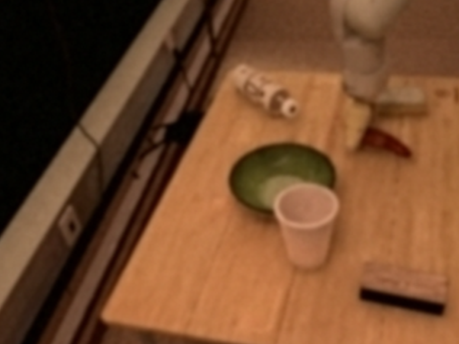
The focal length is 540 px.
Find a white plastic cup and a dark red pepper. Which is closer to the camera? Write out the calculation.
White plastic cup: at (305, 234), depth ≈ 84.5 cm
Dark red pepper: at (381, 138), depth ≈ 111.1 cm
Comparison: 84.5 < 111.1
Closer: white plastic cup
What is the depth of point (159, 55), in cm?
165.0
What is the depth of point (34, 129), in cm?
128.1
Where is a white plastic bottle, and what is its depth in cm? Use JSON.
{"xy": [273, 102], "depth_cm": 122.2}
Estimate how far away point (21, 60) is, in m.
1.215
